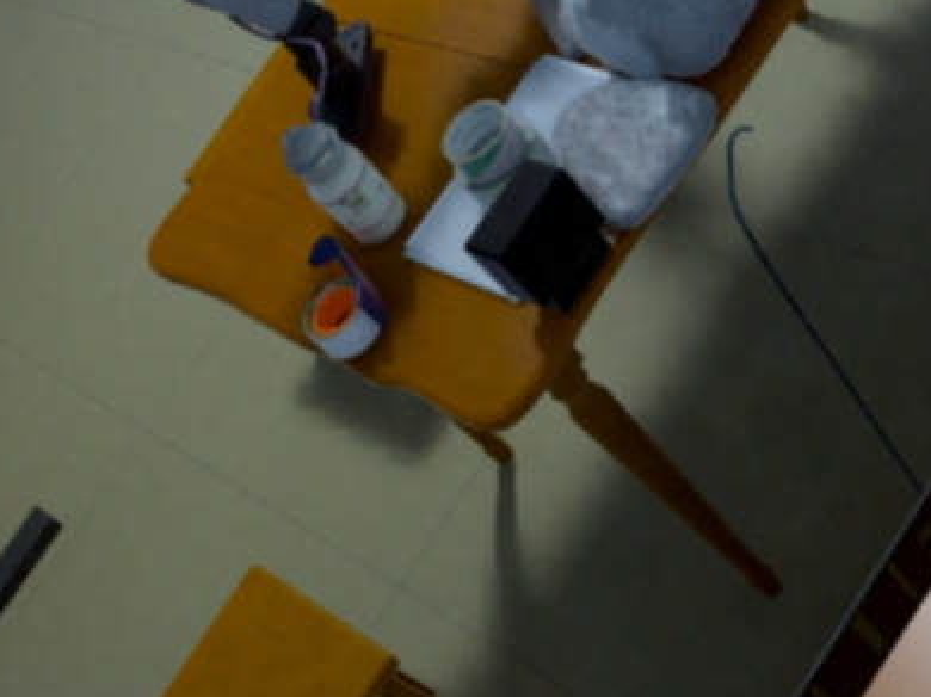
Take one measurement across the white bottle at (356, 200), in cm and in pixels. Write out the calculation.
True size ≈ 7.4 cm
Endpoints: (339, 220), (379, 174)
Apparent size = √((379 - 339)² + (220 - 174)²) = 61 px
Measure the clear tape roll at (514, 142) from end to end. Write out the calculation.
True size ≈ 8.8 cm
Endpoints: (456, 169), (510, 114)
Apparent size = √((510 - 456)² + (169 - 114)²) = 77 px
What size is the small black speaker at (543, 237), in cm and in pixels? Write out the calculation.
True size ≈ 14.1 cm
Endpoints: (506, 292), (579, 186)
Apparent size = √((579 - 506)² + (292 - 186)²) = 129 px
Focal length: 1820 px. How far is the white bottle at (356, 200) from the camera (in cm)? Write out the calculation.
Depth = focal length × true size / apparent size = 1820 × 7.4 / 61 = 220.8 cm
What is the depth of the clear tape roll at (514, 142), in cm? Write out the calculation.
Depth = focal length × true size / apparent size = 1820 × 8.8 / 77 = 208.0 cm
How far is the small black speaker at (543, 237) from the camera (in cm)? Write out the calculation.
Depth = focal length × true size / apparent size = 1820 × 14.1 / 129 = 198.9 cm
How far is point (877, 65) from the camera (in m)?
2.939
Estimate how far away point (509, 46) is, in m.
2.317
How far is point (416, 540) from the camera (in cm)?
301.2
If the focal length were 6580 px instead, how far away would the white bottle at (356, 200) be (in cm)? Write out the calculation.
Depth = focal length × true size / apparent size = 6580 × 7.4 / 61 = 798.2 cm
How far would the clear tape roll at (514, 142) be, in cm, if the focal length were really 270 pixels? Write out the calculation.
Depth = focal length × true size / apparent size = 270 × 8.8 / 77 = 30.9 cm
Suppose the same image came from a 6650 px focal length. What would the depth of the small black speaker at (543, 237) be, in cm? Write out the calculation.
Depth = focal length × true size / apparent size = 6650 × 14.1 / 129 = 726.9 cm
